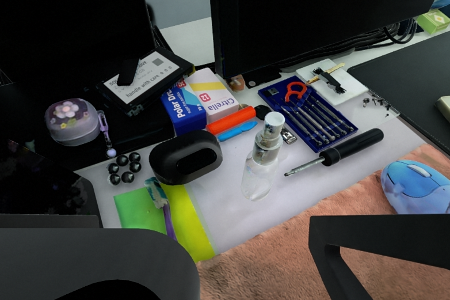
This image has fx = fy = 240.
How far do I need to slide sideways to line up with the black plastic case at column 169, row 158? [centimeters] Close to 4.2 cm left.
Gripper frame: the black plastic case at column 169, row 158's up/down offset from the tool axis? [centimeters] 1.4 cm up in the wrist view.
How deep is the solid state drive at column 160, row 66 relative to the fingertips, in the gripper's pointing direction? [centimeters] Approximately 21.7 cm.
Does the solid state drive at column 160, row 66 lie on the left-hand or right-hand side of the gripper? For the solid state drive at column 160, row 66, it's left.
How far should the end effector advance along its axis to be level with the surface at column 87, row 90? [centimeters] Roughly 21.6 cm.
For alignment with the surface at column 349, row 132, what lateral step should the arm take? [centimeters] 17.0 cm right or so.
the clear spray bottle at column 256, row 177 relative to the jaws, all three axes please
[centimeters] Head 4.0 cm right, 0.1 cm up and 10.5 cm forward.
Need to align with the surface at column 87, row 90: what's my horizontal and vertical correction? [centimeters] The move is 16.0 cm left and 9.2 cm up.
